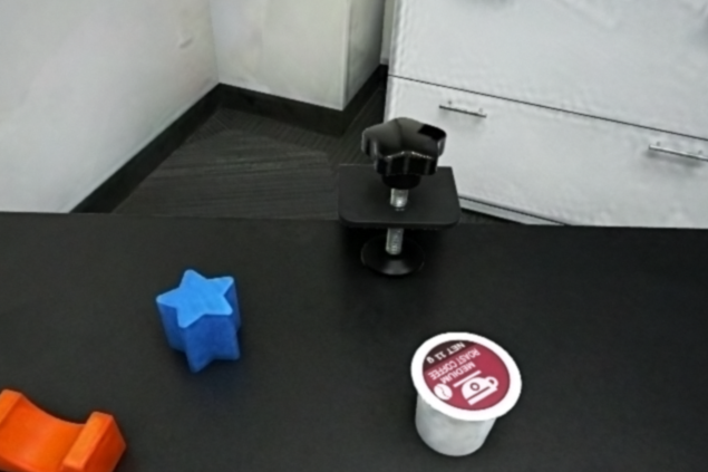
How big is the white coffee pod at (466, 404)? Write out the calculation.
True size: about 6.0 cm
Endpoints: (466, 332), (466, 454)
Size in the image = 454 - 332 = 122 px
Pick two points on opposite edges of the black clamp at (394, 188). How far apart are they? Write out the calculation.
True size: about 9.9 cm
Endpoints: (382, 123), (411, 275)
Size in the image = sqrt((411 - 382)^2 + (275 - 123)^2) = 155 px
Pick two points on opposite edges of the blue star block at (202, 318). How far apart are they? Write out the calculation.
True size: about 5.3 cm
Endpoints: (188, 270), (215, 359)
Size in the image = sqrt((215 - 188)^2 + (359 - 270)^2) = 93 px
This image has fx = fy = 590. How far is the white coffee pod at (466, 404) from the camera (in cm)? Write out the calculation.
Distance from the camera = focal length * true size / size in the image = 590 * 6.0 / 122 = 29.0 cm
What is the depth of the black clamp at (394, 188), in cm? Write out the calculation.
Distance from the camera = focal length * true size / size in the image = 590 * 9.9 / 155 = 37.7 cm
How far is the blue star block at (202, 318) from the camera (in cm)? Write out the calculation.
Distance from the camera = focal length * true size / size in the image = 590 * 5.3 / 93 = 33.6 cm
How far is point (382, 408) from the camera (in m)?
0.318
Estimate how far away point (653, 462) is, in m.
0.295
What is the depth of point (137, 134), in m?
1.769
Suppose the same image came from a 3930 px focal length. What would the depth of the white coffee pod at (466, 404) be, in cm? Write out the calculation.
Distance from the camera = focal length * true size / size in the image = 3930 * 6.0 / 122 = 193.3 cm
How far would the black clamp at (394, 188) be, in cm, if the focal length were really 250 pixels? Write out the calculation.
Distance from the camera = focal length * true size / size in the image = 250 * 9.9 / 155 = 16.0 cm
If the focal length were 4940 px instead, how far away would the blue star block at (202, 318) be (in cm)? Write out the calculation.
Distance from the camera = focal length * true size / size in the image = 4940 * 5.3 / 93 = 281.5 cm
